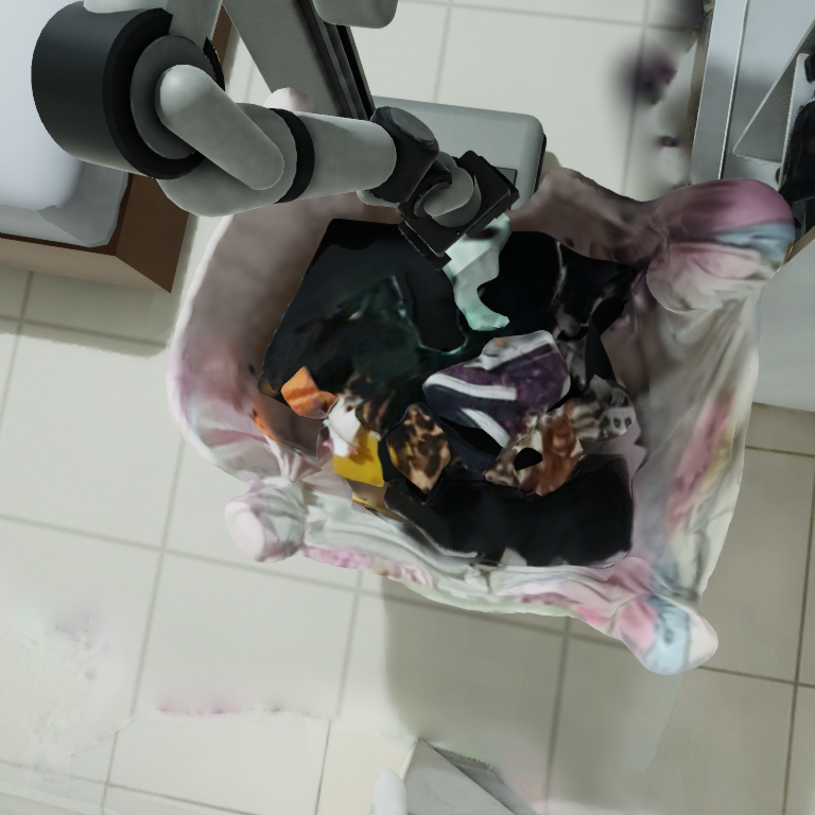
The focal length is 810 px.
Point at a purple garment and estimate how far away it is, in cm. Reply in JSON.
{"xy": [503, 367], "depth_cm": 107.2}
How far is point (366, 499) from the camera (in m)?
1.281
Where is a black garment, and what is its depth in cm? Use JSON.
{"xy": [474, 518], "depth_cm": 115.4}
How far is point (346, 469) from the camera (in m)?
1.117
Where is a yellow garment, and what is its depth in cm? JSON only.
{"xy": [358, 461], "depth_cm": 111.5}
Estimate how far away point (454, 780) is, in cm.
160.7
